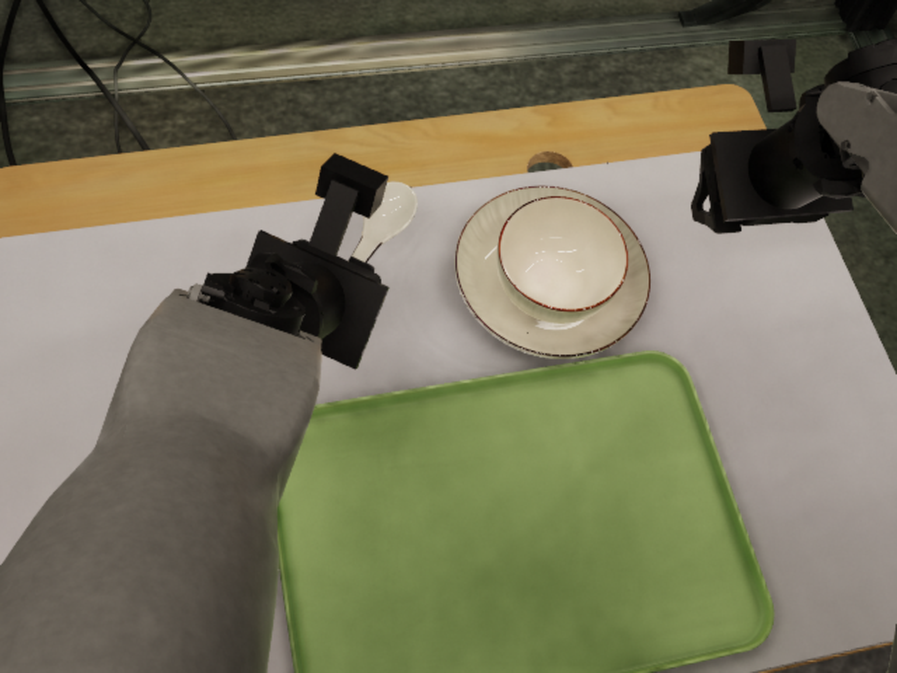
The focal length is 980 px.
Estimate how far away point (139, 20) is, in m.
1.833
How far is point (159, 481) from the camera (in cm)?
36.5
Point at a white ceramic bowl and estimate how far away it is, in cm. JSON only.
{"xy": [572, 275], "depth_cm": 89.7}
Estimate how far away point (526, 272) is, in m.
0.893
